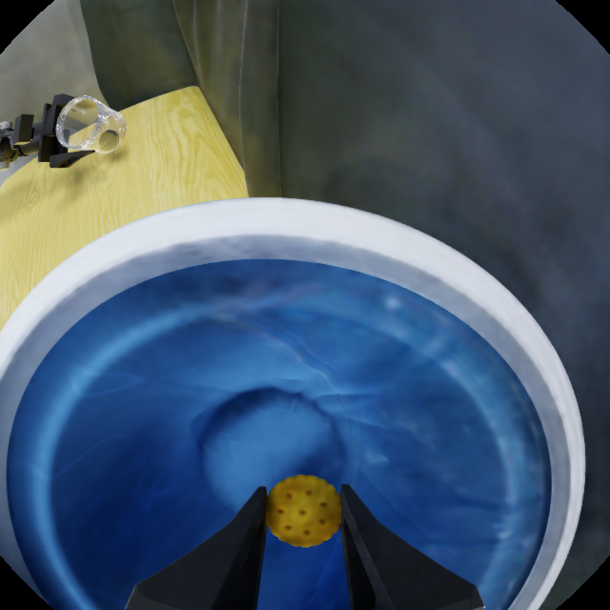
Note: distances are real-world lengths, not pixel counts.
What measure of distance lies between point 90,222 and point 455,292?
48.5 cm

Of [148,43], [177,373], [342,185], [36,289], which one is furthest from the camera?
[148,43]

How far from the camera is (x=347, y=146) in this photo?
0.131 metres

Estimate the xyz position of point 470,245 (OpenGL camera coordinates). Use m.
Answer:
(0.074, 0.027, -0.104)

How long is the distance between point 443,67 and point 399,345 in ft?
0.346

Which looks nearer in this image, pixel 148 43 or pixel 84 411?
pixel 84 411

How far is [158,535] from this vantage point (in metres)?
0.119

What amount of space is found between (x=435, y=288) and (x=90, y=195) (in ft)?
1.737

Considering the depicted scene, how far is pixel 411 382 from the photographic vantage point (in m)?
0.112

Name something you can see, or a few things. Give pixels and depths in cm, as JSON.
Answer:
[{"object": "golden cracker", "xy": [313, 500], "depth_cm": 9.5}, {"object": "clear jar", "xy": [91, 138], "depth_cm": 25.3}]

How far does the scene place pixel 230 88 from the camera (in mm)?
274

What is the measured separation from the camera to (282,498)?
96mm

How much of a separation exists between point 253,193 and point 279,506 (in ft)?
0.866

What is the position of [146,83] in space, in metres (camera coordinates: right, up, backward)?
(-0.395, 0.551, -0.433)

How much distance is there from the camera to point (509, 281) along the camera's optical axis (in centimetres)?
9.3

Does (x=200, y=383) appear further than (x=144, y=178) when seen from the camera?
No

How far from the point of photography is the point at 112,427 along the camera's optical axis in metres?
0.100

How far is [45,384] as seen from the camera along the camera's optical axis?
61 mm
